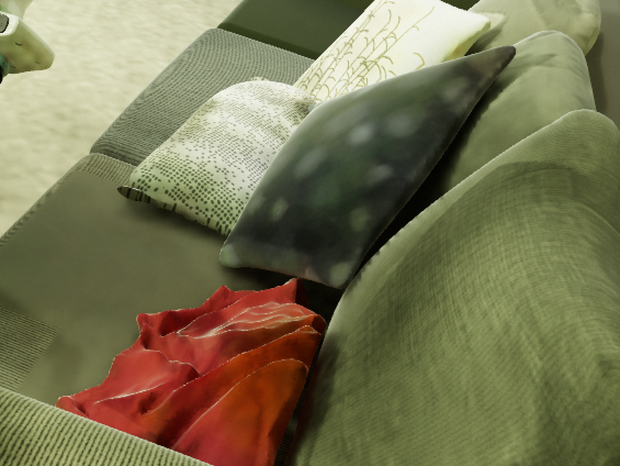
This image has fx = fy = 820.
the dark patterned pillow near (322, 226) camera range	1.23 meters.
the point at (509, 163) / the dark patterned pillow near (322, 226) distance	0.31 meters.
d(the point at (216, 107), the point at (212, 88))	0.30 meters.
distance camera to the point at (542, 376)	0.76 meters.
the point at (212, 88) behind the point at (182, 135) (depth)	0.39 meters.
camera range to the point at (509, 163)	1.02 meters.
the point at (319, 193) to the point at (542, 376) dist	0.58 meters.
depth order the point at (474, 386) vs the point at (216, 107) - farther	The point at (216, 107).
